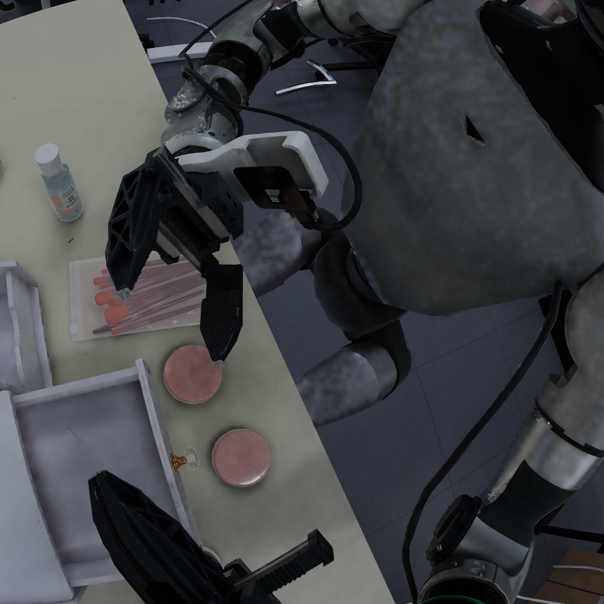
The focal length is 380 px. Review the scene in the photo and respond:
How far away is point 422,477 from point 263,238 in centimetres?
109.2

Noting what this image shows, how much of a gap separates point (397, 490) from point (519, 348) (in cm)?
87.3

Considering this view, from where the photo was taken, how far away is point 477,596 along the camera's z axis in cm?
16.0

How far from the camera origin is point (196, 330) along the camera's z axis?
14.44 inches

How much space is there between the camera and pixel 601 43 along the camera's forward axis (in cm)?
11.4

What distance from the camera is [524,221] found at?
0.622 ft

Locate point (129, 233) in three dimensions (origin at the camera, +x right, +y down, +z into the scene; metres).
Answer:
(-0.079, -0.032, 0.164)

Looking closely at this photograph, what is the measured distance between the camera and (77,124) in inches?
15.25

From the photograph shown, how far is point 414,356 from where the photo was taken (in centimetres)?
135.4

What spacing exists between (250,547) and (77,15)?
31.78 inches

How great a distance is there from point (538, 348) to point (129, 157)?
0.44 m

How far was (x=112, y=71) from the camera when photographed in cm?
42.6

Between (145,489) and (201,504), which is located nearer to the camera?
(145,489)

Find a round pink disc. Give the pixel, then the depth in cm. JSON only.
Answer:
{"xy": [201, 383], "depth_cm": 33.8}

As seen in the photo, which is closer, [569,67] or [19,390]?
[569,67]

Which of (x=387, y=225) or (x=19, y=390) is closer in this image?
(x=19, y=390)

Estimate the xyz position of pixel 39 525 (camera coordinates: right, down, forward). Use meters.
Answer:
(-0.169, 0.145, 0.178)

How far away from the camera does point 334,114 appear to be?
5.221 ft
